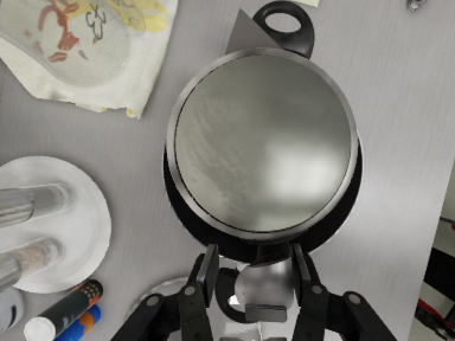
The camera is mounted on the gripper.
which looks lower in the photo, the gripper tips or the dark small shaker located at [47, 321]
the dark small shaker located at [47, 321]

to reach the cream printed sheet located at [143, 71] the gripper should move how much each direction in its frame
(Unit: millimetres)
183 left; 166 up; 231 forward

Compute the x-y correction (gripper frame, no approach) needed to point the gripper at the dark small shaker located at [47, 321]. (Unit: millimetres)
273 left; 162 down

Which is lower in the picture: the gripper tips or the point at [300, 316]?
the point at [300, 316]

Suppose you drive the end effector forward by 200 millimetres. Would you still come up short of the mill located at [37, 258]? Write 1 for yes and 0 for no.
0

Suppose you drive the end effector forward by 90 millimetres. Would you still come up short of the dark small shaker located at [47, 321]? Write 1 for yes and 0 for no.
0

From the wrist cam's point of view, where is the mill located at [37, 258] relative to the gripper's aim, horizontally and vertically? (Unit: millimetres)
328 left; 109 down

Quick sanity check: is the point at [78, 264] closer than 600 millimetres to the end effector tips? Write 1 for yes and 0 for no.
1

